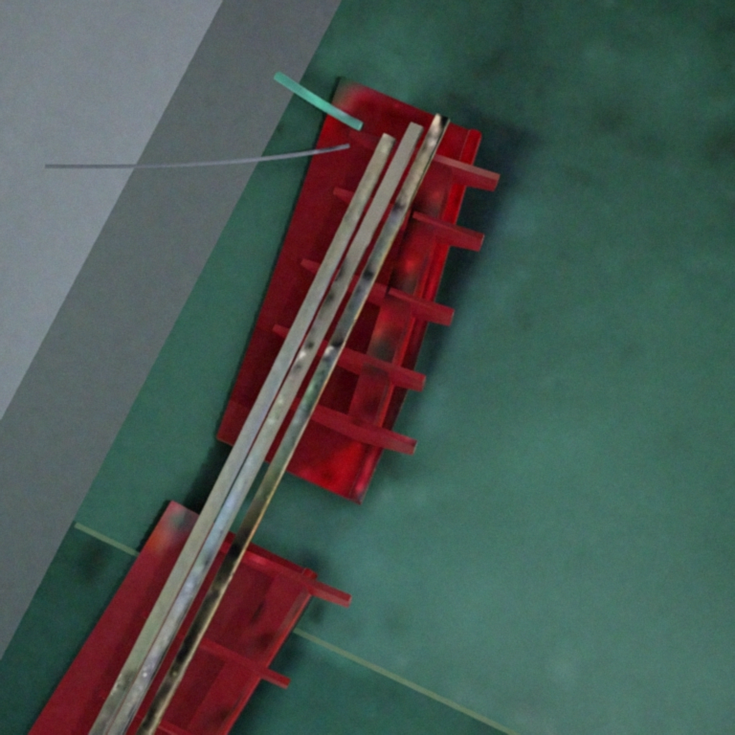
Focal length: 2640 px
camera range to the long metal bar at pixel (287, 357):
116.7 centimeters
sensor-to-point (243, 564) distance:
116.5 centimeters
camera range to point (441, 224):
117.6 centimeters
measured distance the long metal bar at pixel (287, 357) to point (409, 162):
11.1 centimeters
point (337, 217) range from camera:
120.6 centimeters
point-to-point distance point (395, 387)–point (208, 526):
11.0 centimeters
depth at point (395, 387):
118.9 centimeters
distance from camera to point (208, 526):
114.8 centimeters
